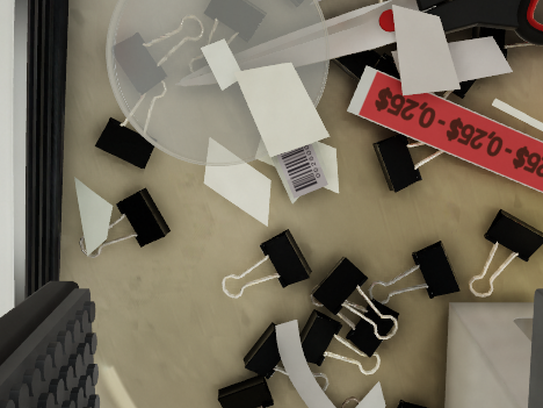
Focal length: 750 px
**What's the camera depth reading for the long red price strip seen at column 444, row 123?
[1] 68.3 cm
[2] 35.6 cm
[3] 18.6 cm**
2

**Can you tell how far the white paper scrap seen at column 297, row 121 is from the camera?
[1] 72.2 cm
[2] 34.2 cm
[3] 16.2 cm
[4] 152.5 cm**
2

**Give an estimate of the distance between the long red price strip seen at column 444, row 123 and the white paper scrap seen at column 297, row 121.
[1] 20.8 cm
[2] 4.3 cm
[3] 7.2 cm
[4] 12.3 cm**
3

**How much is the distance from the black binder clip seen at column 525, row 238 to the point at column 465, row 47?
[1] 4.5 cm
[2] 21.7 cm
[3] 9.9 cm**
3

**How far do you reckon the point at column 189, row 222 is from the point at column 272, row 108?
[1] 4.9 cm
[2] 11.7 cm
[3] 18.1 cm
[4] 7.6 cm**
4

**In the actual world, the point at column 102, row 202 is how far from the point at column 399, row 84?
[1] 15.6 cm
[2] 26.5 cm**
1

